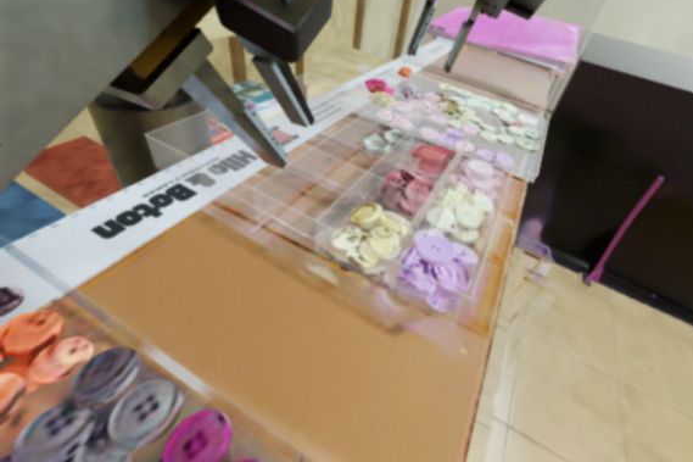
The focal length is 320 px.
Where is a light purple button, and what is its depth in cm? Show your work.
Position in the image: (431, 244)
Edges: (415, 249), (455, 249)
Apparent size = 455 - 415 = 40 px
True size ≈ 2.5 cm
Distance from the camera = focal length × true size / apparent size = 320 × 2.5 / 40 = 20.0 cm
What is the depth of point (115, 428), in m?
0.12
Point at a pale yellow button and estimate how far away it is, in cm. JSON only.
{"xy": [454, 195], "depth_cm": 26.1}
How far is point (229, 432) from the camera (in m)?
0.12
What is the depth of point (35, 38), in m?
0.06
